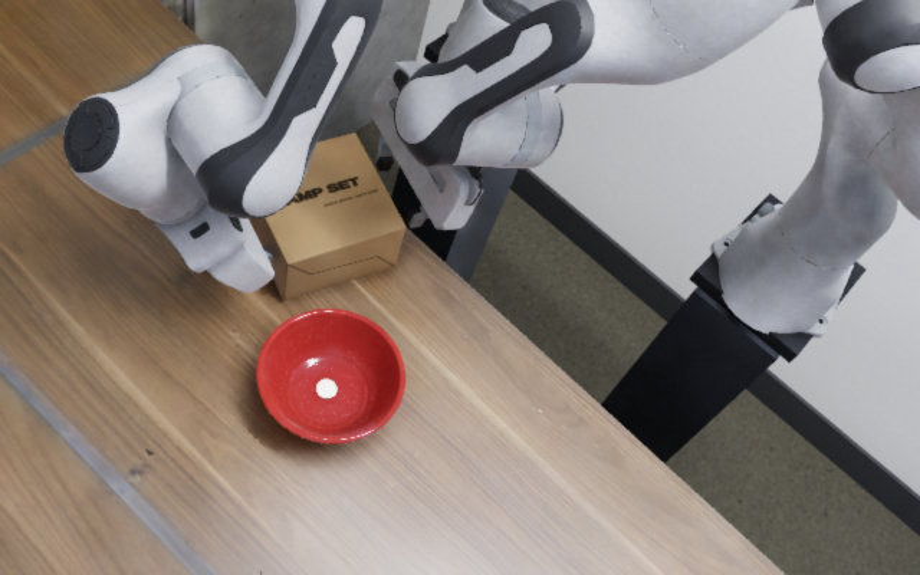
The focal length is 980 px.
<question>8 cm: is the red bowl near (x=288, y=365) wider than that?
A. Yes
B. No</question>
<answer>A. Yes</answer>
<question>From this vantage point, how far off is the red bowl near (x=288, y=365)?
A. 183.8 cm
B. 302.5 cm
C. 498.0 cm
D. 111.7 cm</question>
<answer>D. 111.7 cm</answer>
